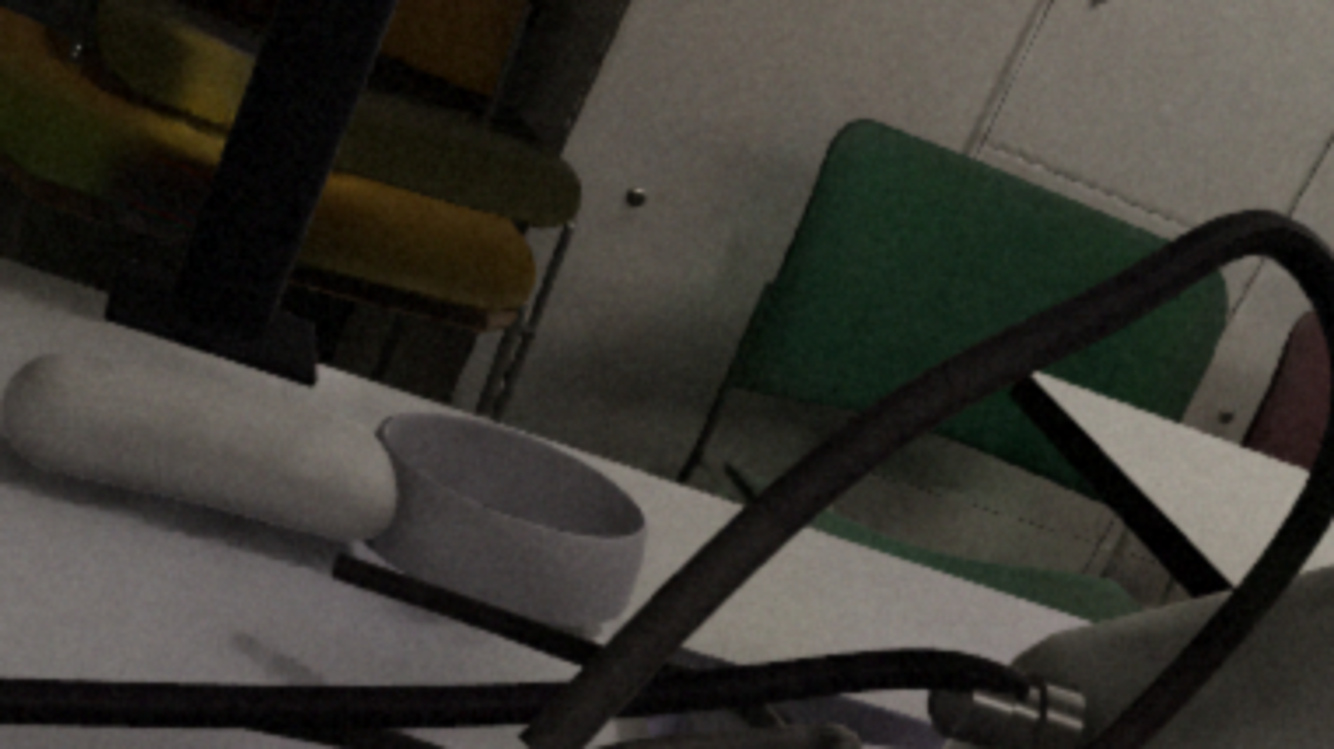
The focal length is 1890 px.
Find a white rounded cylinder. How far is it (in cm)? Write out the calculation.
Location: (337, 470)
Opposite edges: (21, 370), (643, 561)
Size in pixels = sqrt((643 - 21)^2 + (561 - 370)^2) = 651 px
Physical size ≈ 17.2 cm
Depth = focal length * physical size / size in pixels = 1890 * 17.2 / 651 = 49.9 cm
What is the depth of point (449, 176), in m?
1.661
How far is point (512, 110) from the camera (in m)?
1.971
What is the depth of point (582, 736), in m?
0.230
